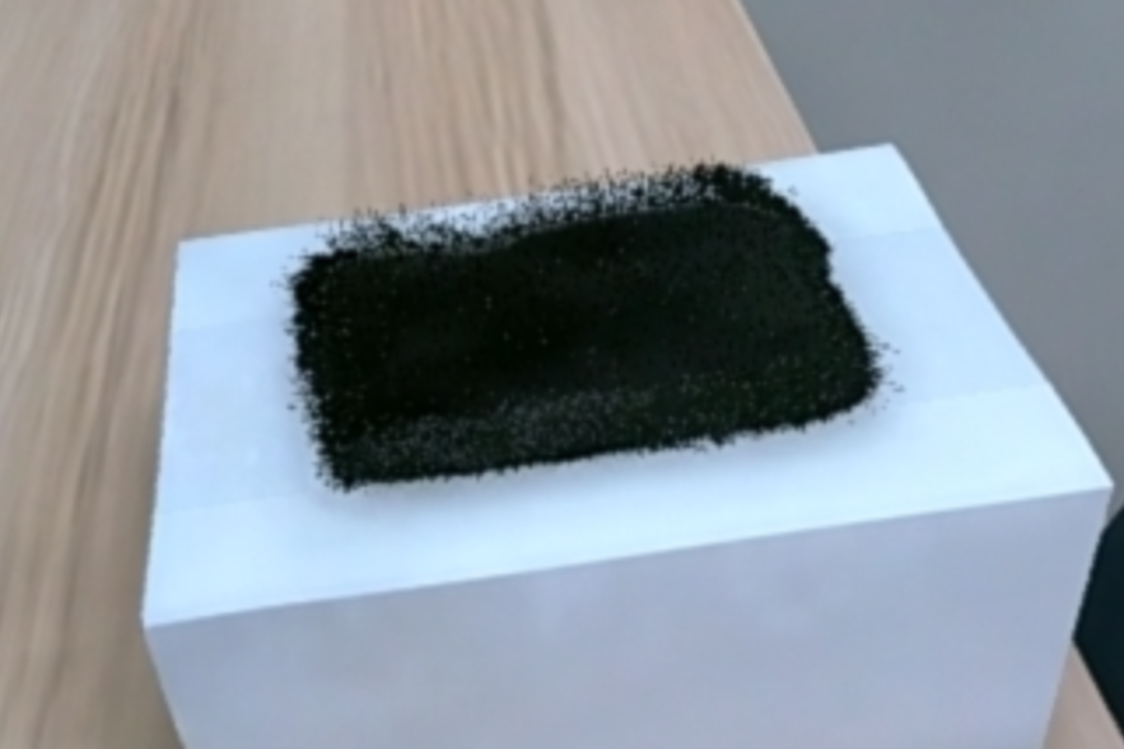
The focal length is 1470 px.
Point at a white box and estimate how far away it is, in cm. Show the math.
Location: (817, 554)
Edges: (147, 577), (1088, 443)
Size in the image = sqrt((1088 - 147)^2 + (577 - 443)^2) = 950 px
Real size ≈ 15.4 cm
Depth = focal length * real size / size in the image = 1470 * 15.4 / 950 = 23.8 cm
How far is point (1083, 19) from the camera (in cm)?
81.0
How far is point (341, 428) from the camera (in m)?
0.253
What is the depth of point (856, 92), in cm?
94.7
